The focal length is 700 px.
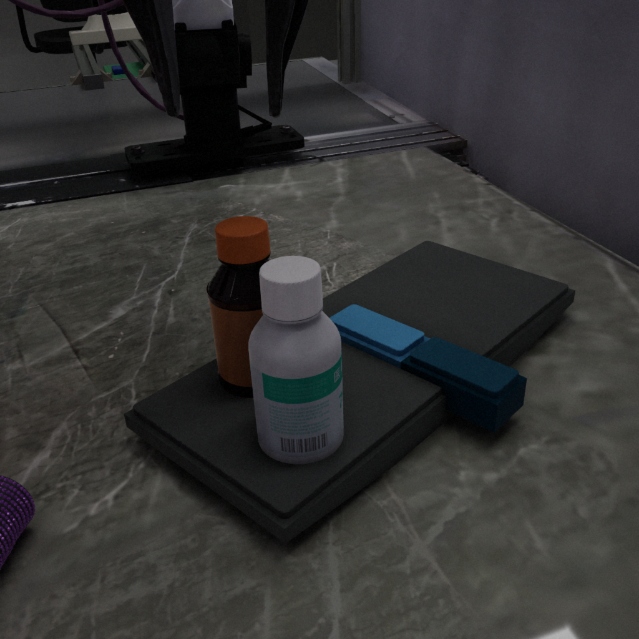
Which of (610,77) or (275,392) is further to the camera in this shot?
(610,77)

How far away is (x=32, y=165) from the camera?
0.835 m

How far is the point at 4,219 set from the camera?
0.702 metres

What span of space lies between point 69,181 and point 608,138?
1.839 ft

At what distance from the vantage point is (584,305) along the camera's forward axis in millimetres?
517

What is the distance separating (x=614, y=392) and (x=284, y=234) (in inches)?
12.92

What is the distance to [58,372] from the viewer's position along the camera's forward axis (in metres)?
0.468

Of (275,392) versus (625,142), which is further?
(625,142)

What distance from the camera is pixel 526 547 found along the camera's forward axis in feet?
1.080

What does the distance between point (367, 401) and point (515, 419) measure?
91 mm

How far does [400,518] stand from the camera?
348 mm

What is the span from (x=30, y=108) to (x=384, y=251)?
2.360ft

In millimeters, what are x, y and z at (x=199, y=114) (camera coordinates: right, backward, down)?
(-131, -766, -223)

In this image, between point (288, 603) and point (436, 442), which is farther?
point (436, 442)

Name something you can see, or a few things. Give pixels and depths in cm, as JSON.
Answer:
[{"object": "dark grey slab", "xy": [220, 430], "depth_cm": 37.2}, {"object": "dark blue block", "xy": [472, 384], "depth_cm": 38.4}, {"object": "white pill bottle", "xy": [286, 408], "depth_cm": 33.1}]

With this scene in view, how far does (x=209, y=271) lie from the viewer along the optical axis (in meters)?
0.588

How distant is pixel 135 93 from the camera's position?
112.0 centimetres

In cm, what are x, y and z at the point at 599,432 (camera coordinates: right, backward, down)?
(15.8, -39.6, 6.4)
